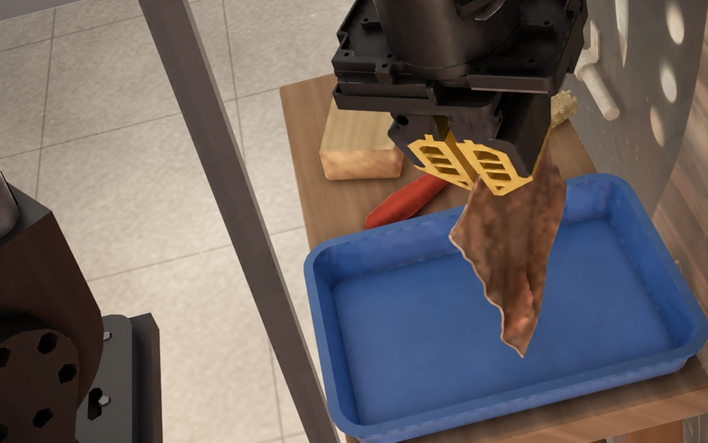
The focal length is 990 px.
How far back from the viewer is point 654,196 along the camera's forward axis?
97.0cm

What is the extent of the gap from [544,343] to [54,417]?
430mm

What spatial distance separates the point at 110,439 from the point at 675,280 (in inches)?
15.52

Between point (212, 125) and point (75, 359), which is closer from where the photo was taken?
point (75, 359)

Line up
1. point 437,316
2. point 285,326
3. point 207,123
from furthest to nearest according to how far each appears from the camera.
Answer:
point 285,326, point 207,123, point 437,316

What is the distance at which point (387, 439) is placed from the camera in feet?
2.00

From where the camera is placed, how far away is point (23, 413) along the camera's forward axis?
0.26 meters

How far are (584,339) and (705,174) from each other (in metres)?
0.25

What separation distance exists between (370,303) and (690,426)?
20.10 inches

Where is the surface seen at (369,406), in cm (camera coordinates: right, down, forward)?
(1.0, 12.0, 63.7)

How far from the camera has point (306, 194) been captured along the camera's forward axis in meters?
0.80

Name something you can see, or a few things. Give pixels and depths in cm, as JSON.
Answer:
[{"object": "cloth", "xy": [511, 268], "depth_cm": 52.2}]

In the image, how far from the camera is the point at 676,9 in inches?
30.98

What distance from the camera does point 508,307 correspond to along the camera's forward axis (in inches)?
20.67

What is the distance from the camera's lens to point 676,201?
35.61 inches

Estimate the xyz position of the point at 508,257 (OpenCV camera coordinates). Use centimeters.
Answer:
(8.1, 1.9, 51.5)

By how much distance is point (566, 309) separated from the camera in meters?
0.66

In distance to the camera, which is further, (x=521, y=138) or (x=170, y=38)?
(x=170, y=38)
